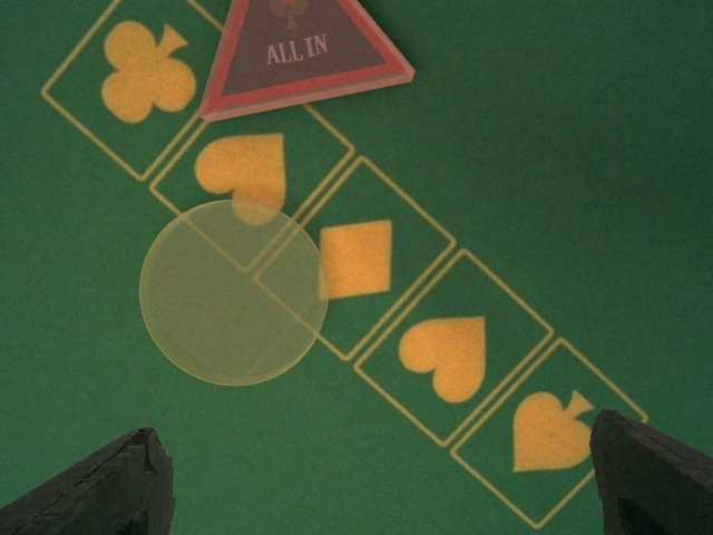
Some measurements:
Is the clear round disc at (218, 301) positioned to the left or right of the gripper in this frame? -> left
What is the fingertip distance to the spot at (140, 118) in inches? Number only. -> 5
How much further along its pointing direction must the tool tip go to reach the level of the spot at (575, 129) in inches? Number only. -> 4
